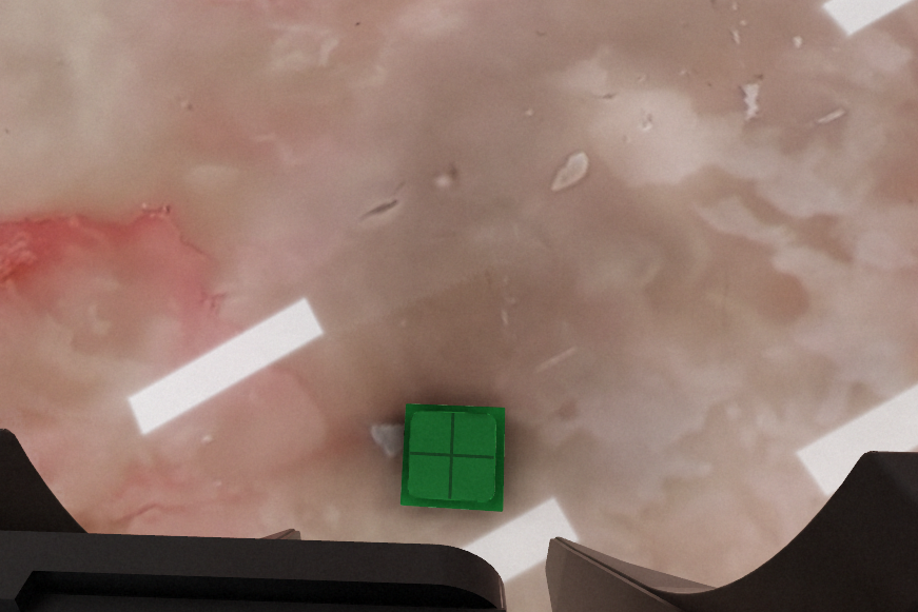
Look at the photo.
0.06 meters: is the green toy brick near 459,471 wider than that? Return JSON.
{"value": false}
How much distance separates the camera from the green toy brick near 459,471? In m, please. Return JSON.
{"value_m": 0.195}
